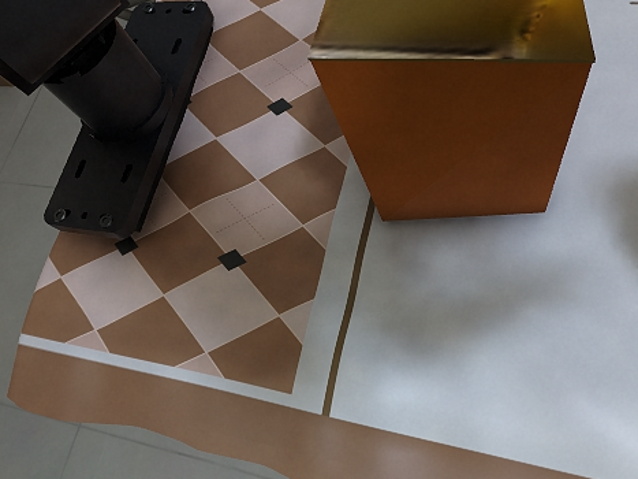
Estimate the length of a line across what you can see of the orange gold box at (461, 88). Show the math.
Real size ≈ 10.3 cm
Opposite edges: (322, 88), (584, 88)
Size in the image = 584 − 322 = 262 px
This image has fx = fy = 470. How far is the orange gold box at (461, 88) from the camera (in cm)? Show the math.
Depth = focal length × real size ÷ size in the image = 470 × 10.3 ÷ 262 = 18.5 cm
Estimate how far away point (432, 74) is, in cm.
18.5
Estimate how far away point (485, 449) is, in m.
0.24
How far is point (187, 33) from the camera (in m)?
0.36
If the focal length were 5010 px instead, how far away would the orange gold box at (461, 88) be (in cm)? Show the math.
Depth = focal length × real size ÷ size in the image = 5010 × 10.3 ÷ 262 = 197.0 cm
